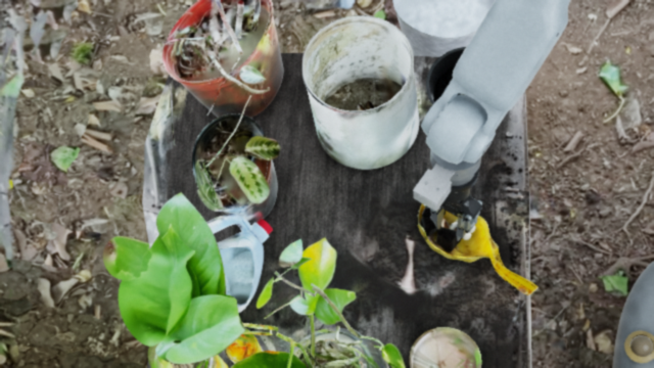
Checking: how far is the yellow scoop at 483,249 from my camera right now? Answer in m. -> About 2.06 m.
Need depth of the large red pot at 226,70 from the camera. Answer in m. -> That's 2.14 m.
Is the separation between the white bucket at 381,76 and the camera under 5 m? True or false? -> true
Which one is more in the foreground, pixel 238,228 or pixel 496,85? -> Pixel 496,85 is the nearer one.
